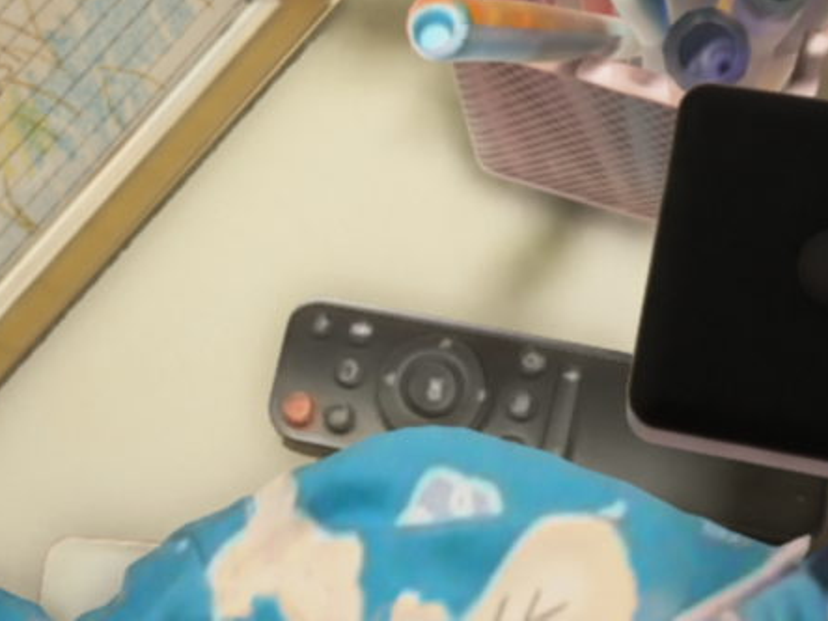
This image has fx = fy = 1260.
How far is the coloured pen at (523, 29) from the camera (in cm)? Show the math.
True span ~ 1.1 cm
Edge pixels: (523, 63), (524, 0)
Apparent span = sqrt((524 - 523)**2 + (63 - 0)**2) = 63 px
Distance = focal length * true span / apparent span = 1260 * 1.1 / 63 = 22.0 cm
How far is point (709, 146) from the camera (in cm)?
14.5
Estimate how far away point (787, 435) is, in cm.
13.7
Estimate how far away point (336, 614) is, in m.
0.282
